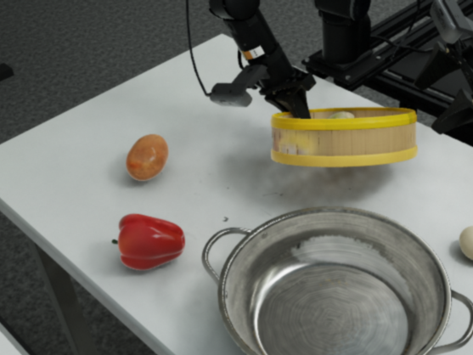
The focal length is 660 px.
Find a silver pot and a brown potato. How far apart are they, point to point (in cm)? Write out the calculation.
Silver pot: pixel (284, 307), depth ≈ 86.2 cm
Brown potato: pixel (144, 154), depth ≈ 103.6 cm
Offset across the image ≈ 30.1 cm
Depth offset = 103.6 - 86.2 = 17.4 cm
Straight-line distance = sqrt(offset across the image^2 + depth offset^2) = sqrt(30.1^2 + 17.4^2) = 34.8 cm
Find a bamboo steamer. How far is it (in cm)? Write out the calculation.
Location: (354, 141)
Edges: (271, 139), (416, 135)
Span in the image = sqrt((416 - 271)^2 + (139 - 135)^2) = 145 px
True span ≈ 20.8 cm
Distance = focal length * true span / span in the image = 660 * 20.8 / 145 = 94.7 cm
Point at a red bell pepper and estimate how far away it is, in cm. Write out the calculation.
Location: (145, 237)
Edges: (118, 236), (182, 252)
Span in the image = sqrt((182 - 118)^2 + (252 - 236)^2) = 66 px
True span ≈ 9.1 cm
Distance = focal length * true span / span in the image = 660 * 9.1 / 66 = 91.0 cm
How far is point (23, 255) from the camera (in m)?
2.002
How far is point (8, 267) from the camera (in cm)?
196.4
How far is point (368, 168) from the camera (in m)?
1.074
